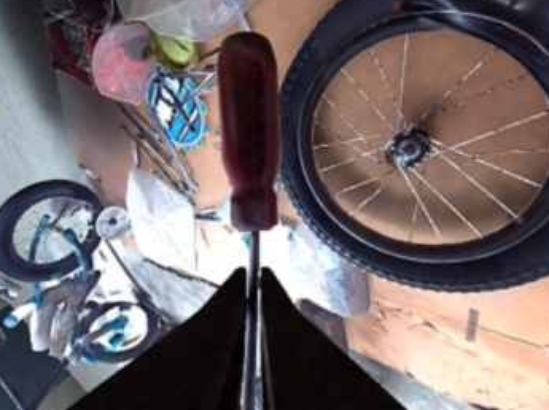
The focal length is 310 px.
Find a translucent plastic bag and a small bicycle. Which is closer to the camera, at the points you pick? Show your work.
Translucent plastic bag: pixel (169, 237), depth ~ 91.9 cm
Small bicycle: pixel (93, 351), depth ~ 128.7 cm
Compare the depths: 91.9 < 128.7
Closer to the camera: translucent plastic bag
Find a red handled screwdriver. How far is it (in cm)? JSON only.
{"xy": [252, 126], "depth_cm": 10.6}
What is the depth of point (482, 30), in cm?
33.0
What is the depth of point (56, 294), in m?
1.17
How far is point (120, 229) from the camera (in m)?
1.15
